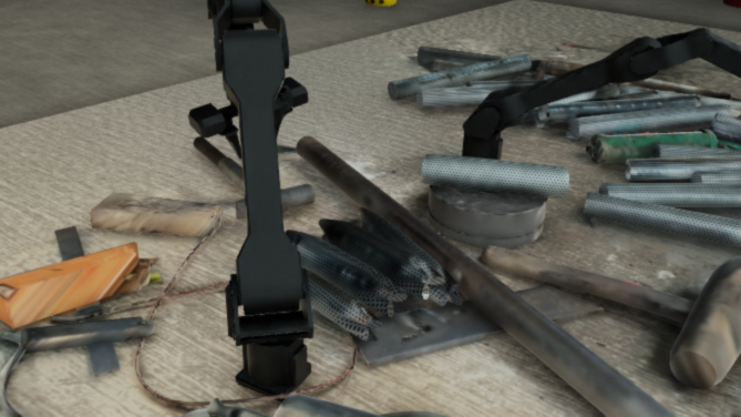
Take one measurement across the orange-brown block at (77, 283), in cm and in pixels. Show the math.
Real size ≈ 6.1 cm
Opposite edges: (71, 259), (83, 304)
Size in the image = √((83 − 71)² + (304 − 259)²) = 47 px
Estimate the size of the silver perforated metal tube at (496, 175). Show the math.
Real size ≈ 21.9 cm
Opposite edges: (422, 168), (568, 183)
Size in the image = √((568 − 422)² + (183 − 168)²) = 147 px
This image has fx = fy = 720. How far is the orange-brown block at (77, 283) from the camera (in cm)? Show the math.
Depth = focal length × real size ÷ size in the image = 720 × 6.1 ÷ 47 = 93.4 cm
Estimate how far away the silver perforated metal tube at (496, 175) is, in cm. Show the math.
Depth = focal length × real size ÷ size in the image = 720 × 21.9 ÷ 147 = 107.3 cm
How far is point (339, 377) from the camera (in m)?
0.79
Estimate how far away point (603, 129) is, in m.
1.47
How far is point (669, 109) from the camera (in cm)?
152.6
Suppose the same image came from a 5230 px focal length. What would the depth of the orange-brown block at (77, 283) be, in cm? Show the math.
Depth = focal length × real size ÷ size in the image = 5230 × 6.1 ÷ 47 = 678.8 cm
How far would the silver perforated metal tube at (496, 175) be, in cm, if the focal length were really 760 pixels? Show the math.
Depth = focal length × real size ÷ size in the image = 760 × 21.9 ÷ 147 = 113.2 cm
